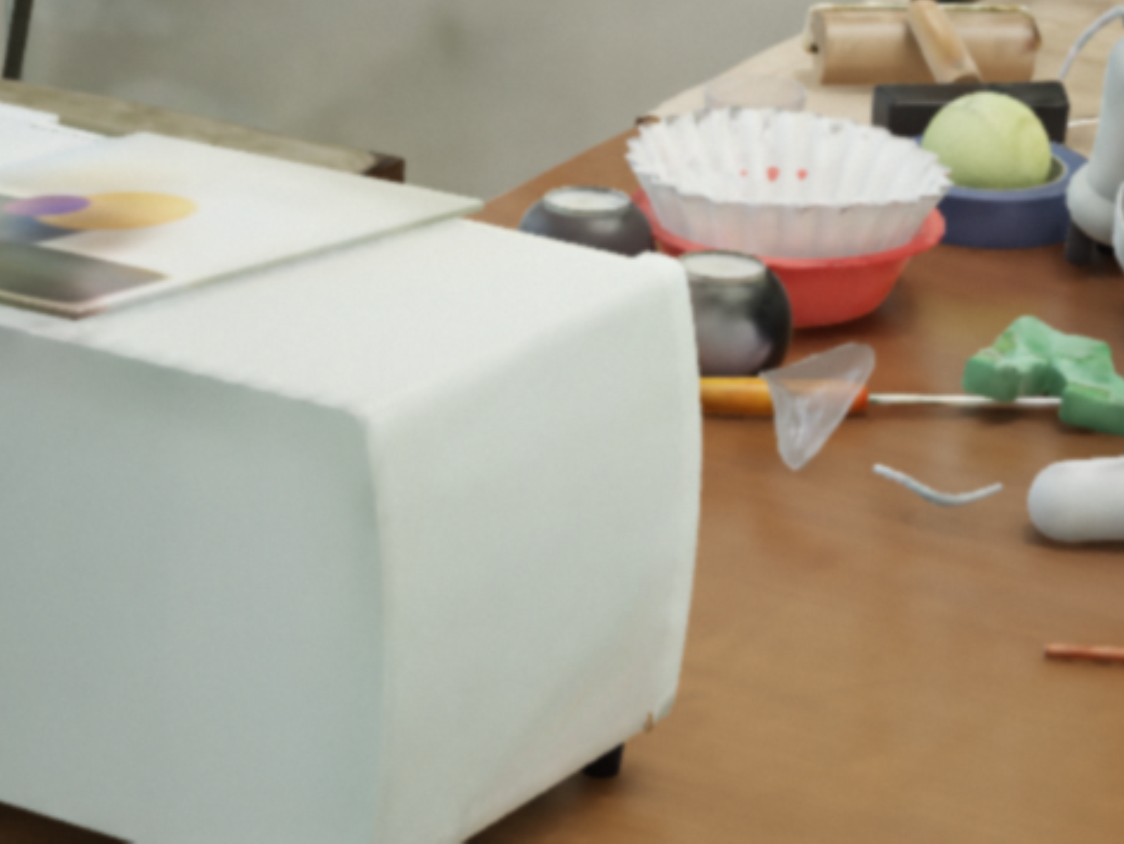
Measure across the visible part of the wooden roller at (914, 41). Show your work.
True size ≈ 12.8 cm
Edges: (803, 45), (1041, 37)
Size in the image = √((1041 − 803)² + (45 − 37)²) = 238 px
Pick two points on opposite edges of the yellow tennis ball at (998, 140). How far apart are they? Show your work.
True size ≈ 6.3 cm
Edges: (921, 140), (1048, 140)
Size in the image = 1048 − 921 = 127 px
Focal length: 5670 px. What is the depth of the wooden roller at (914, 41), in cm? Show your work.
Depth = focal length × true size / size in the image = 5670 × 12.8 / 238 = 304.9 cm
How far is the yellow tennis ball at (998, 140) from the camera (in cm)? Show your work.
Depth = focal length × true size / size in the image = 5670 × 6.3 / 127 = 281.3 cm
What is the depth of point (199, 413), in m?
1.99
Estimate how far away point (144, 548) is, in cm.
201.4
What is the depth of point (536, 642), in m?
2.06
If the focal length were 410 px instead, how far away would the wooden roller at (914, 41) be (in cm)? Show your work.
Depth = focal length × true size / size in the image = 410 × 12.8 / 238 = 22.1 cm
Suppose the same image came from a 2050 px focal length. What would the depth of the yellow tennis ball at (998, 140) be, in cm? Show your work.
Depth = focal length × true size / size in the image = 2050 × 6.3 / 127 = 101.7 cm
